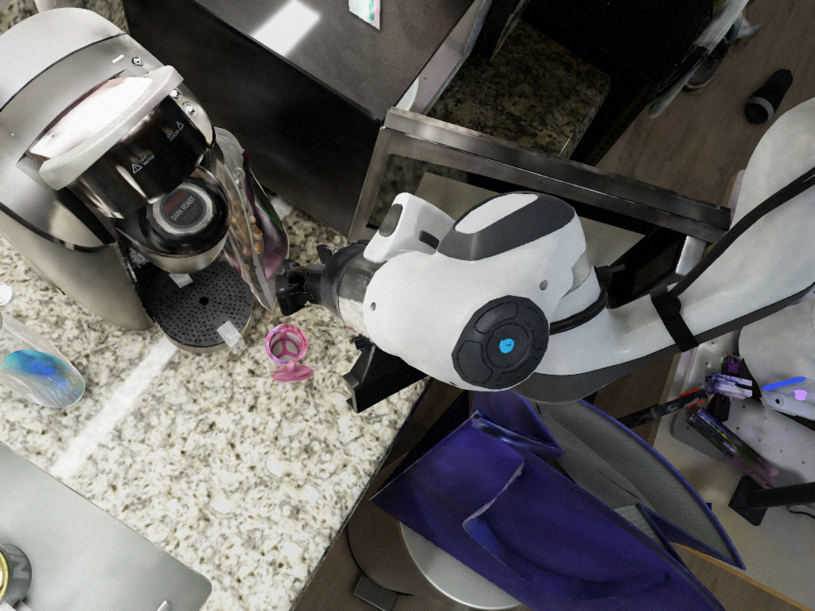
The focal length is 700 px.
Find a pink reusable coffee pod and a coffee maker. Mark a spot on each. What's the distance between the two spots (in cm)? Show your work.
Pink reusable coffee pod: pixel (284, 348), depth ≈ 87.4 cm
Coffee maker: pixel (66, 180), depth ≈ 53.8 cm
Difference in the image plane ≈ 18.5 cm
Depth difference = 87.4 - 53.8 = 33.6 cm
Straight-line distance = sqrt(difference in the image plane^2 + depth difference^2) = sqrt(18.5^2 + 33.6^2) = 38.4 cm
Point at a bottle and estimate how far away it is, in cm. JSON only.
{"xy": [25, 371], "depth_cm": 67.5}
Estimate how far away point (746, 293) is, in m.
0.530
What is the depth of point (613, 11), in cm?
112.7
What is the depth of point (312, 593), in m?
1.590
